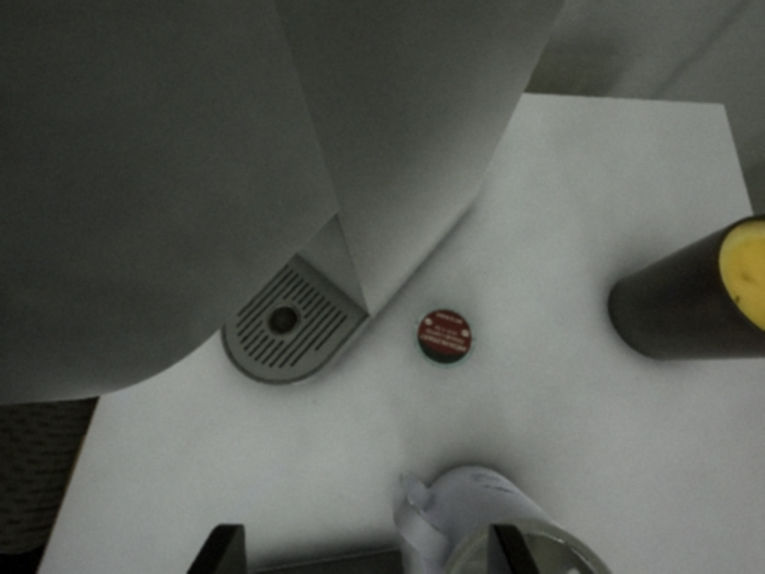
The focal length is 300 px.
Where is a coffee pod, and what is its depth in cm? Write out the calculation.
Location: (443, 349)
Opposite edges: (421, 314), (467, 360)
Size in pixels = √((467 − 421)² + (360 − 314)²) = 65 px
Real size ≈ 4.8 cm
Distance = focal length × real size / size in pixels = 300 × 4.8 / 65 = 22.2 cm
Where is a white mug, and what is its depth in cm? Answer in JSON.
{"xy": [466, 513], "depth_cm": 17.1}
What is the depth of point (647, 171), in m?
0.320
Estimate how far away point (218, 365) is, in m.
0.275
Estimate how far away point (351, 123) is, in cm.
7.4
